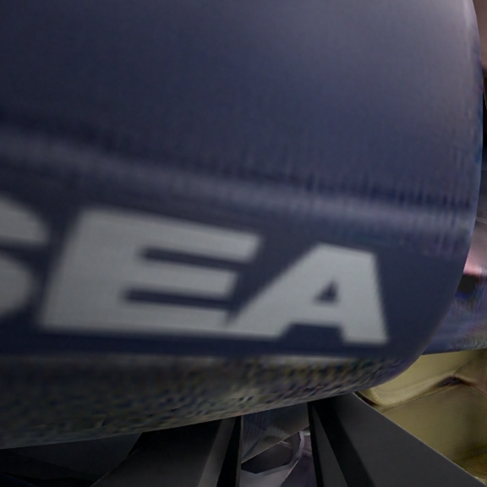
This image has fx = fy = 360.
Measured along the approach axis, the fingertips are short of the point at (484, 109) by 7 cm.
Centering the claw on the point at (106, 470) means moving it 9 cm left and 10 cm down.
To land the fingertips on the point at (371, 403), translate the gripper 9 cm right, 17 cm down and 15 cm forward.
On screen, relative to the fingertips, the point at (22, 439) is lower.
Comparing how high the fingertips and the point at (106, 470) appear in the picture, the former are higher.
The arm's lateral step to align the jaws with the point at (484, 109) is 9 cm right.
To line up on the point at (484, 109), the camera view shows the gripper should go up.
